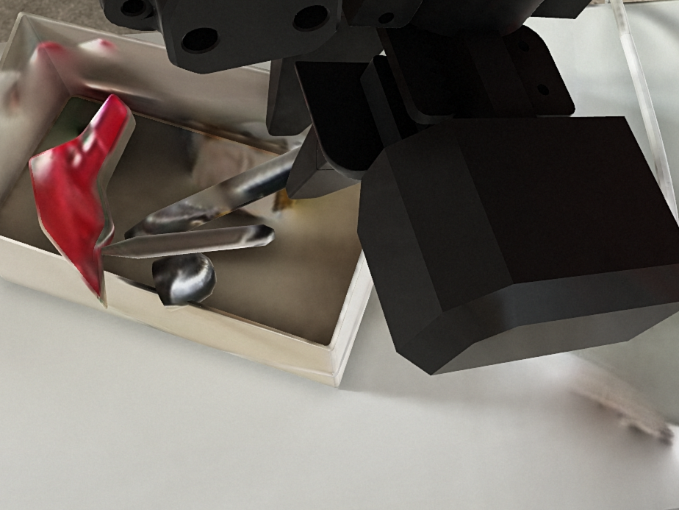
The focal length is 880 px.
camera-to-spot at <488, 130> distance (millimeters)	161
the spot at <541, 215> depth value (millimeters)	156
the spot at <526, 320> vs the spot at <457, 104> closest	spot at <526, 320>
distance between the spot at <526, 320> and the spot at <488, 130> (millimeters)	36
direct distance the spot at <517, 317>–the spot at <541, 215> (millimeters)	20
